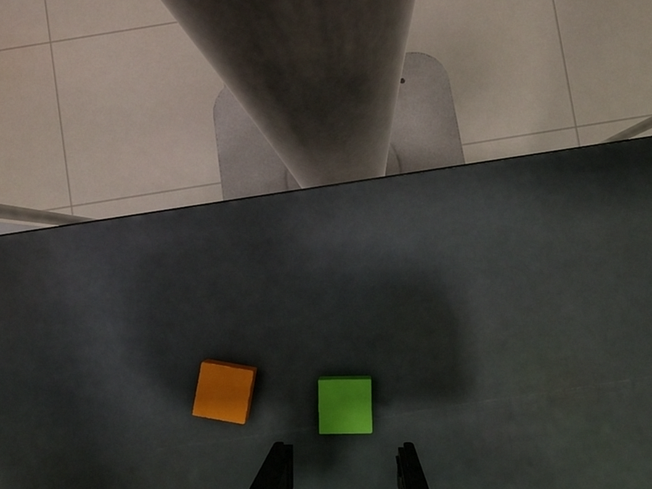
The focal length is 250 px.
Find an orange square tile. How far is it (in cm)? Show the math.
Position in the image: (214, 395)
Endpoints: (197, 386), (252, 396)
Size in the image = √((252 − 197)² + (396 − 386)²) = 56 px
Physical size ≈ 2.7 cm
Distance = focal length × physical size ÷ size in the image = 250 × 2.7 ÷ 56 = 12.1 cm
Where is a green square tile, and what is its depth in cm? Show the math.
Position in the image: (347, 403)
Endpoints: (344, 376), (345, 433)
Size in the image = √((345 − 344)² + (433 − 376)²) = 57 px
Physical size ≈ 2.7 cm
Distance = focal length × physical size ÷ size in the image = 250 × 2.7 ÷ 57 = 11.8 cm
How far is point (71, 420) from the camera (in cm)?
12.7
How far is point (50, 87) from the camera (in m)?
0.890
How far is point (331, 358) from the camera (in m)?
0.127
